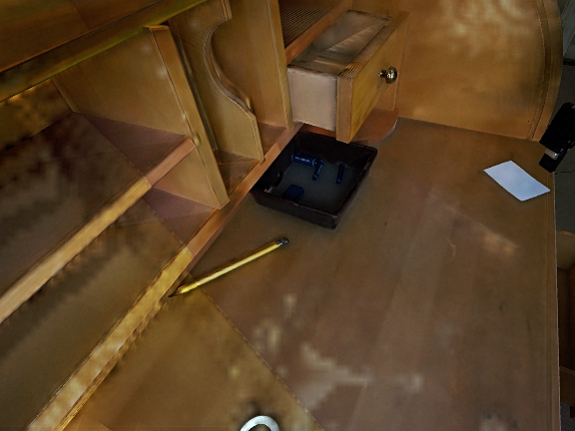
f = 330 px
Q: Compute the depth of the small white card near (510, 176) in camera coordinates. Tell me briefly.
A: Roughly 523 millimeters from the viewpoint.
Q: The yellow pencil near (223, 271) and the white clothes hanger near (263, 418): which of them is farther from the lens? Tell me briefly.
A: Farther: the yellow pencil
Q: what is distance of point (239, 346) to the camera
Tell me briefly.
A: 397 millimeters.
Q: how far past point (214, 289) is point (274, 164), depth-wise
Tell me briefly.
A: About 105 millimeters.
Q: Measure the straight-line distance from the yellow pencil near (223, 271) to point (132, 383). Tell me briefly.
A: Best guess: 161 millimeters.
